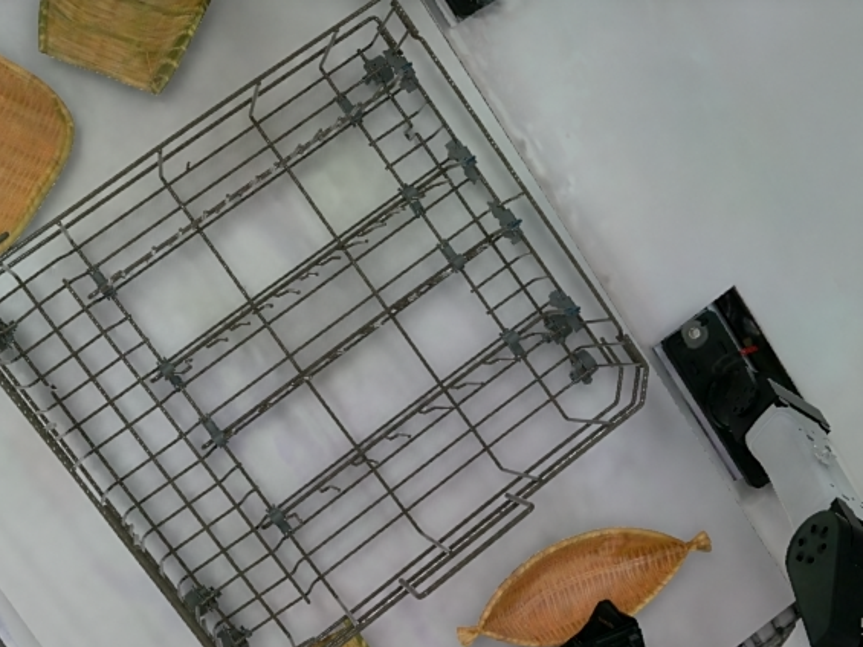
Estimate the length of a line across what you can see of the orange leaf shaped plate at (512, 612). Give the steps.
True size ≈ 29.2 cm
Edge pixels: (456, 636), (706, 532)
Size in the image = sqrt((706 - 456)^2 + (636 - 532)^2) = 271 px
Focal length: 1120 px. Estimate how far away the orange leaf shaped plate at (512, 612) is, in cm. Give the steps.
Distance from the camera = focal length * true size / size in the image = 1120 * 29.2 / 271 = 120.7 cm
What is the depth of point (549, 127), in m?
1.22
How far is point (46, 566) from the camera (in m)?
1.12
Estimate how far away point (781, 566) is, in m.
1.26
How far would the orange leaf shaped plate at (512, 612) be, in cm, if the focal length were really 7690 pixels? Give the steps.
Distance from the camera = focal length * true size / size in the image = 7690 * 29.2 / 271 = 828.6 cm
